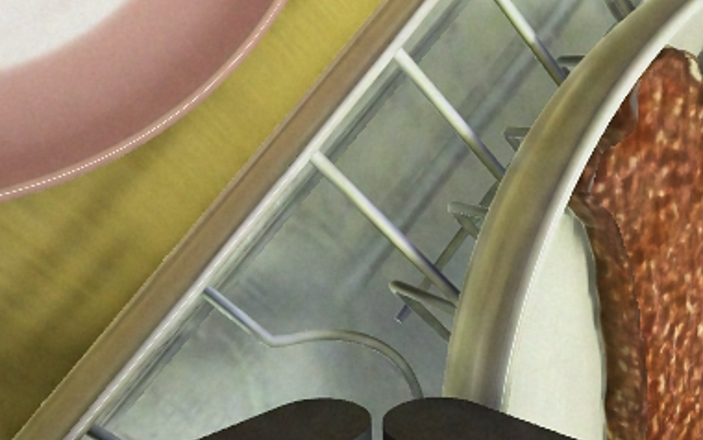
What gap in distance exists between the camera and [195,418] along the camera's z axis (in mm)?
240

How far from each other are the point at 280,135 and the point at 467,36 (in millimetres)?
114

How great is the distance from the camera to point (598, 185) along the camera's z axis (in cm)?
17.4

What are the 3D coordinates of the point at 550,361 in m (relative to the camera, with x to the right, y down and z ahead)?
(0.047, 0.033, 0.194)

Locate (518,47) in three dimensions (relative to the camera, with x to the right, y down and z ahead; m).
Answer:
(0.056, -0.058, 0.273)

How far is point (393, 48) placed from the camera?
163mm

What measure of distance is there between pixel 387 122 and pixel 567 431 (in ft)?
0.34

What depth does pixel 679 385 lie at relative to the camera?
199mm

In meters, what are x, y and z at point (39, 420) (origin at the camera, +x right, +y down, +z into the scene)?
(-0.056, 0.036, 0.157)

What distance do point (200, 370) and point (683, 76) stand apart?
0.15m

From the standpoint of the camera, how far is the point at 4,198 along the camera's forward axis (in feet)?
0.60

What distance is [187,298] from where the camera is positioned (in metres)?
0.15

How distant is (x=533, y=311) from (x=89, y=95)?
12.1cm

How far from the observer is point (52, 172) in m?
0.19

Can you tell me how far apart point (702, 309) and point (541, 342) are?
4.3cm

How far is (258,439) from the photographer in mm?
139

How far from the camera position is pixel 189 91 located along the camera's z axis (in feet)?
0.66
